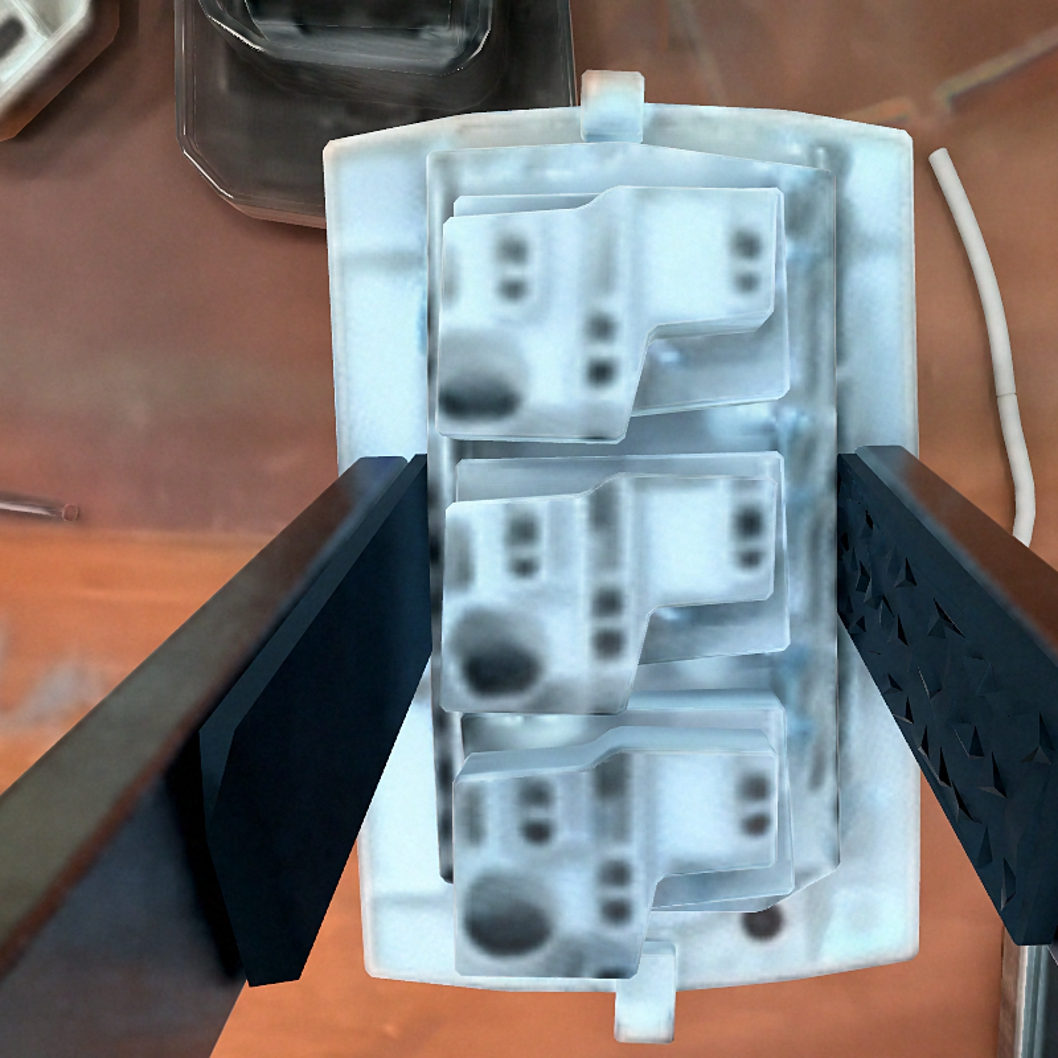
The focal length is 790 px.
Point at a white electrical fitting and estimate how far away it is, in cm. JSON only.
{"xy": [585, 803], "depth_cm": 7.7}
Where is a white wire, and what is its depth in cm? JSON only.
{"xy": [947, 180], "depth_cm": 14.9}
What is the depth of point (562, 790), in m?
0.08
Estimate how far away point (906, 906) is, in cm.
10.3
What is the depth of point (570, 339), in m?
0.07
